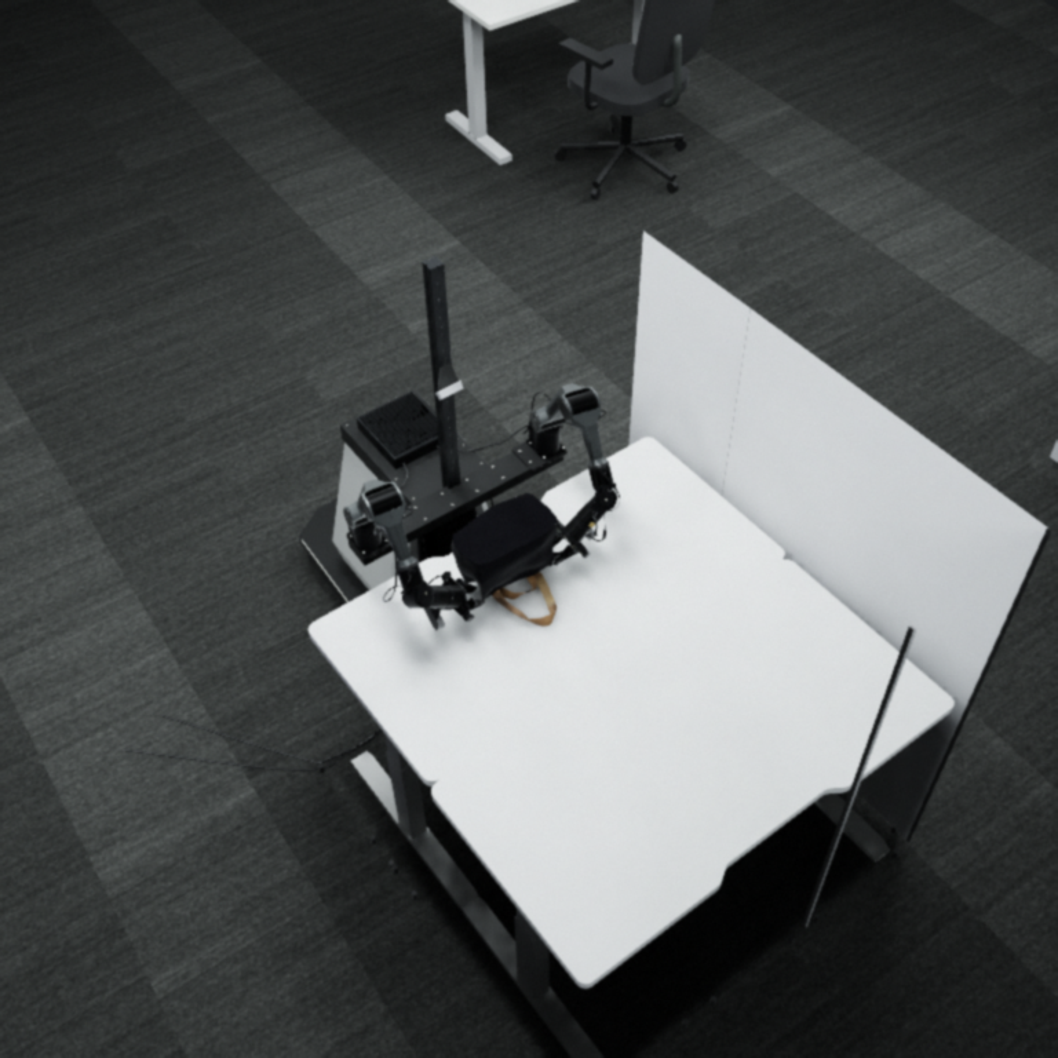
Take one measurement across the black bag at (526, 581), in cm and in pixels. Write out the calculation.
Real size: about 34.3 cm
Opposite edges: (490, 508), (548, 625)
Size in the image = sqrt((548 - 490)^2 + (625 - 508)^2) = 131 px
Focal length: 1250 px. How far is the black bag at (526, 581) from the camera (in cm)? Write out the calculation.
Distance = focal length * real size / size in the image = 1250 * 34.3 / 131 = 327.3 cm
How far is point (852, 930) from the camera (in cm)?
350.2
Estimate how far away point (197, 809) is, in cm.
377.6
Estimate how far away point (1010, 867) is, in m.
3.622
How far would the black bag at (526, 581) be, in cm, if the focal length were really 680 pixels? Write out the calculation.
Distance = focal length * real size / size in the image = 680 * 34.3 / 131 = 178.0 cm
